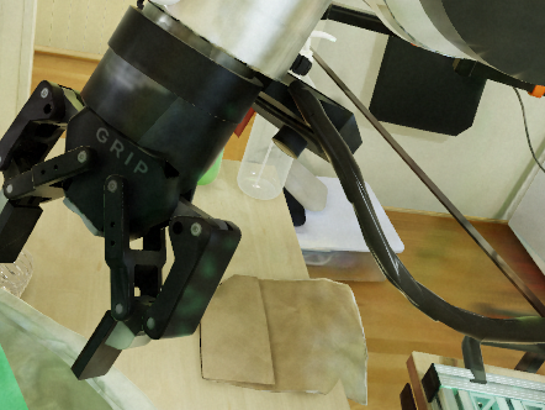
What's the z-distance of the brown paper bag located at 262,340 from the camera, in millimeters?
Somewhere near 790 millimetres.
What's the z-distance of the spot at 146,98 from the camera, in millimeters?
Somewhere near 289 millimetres.
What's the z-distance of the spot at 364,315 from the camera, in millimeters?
Somewhere near 2234 millimetres.
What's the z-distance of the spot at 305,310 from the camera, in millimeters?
Somewhere near 842 millimetres.
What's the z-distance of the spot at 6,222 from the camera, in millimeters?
Somewhere near 354 millimetres.
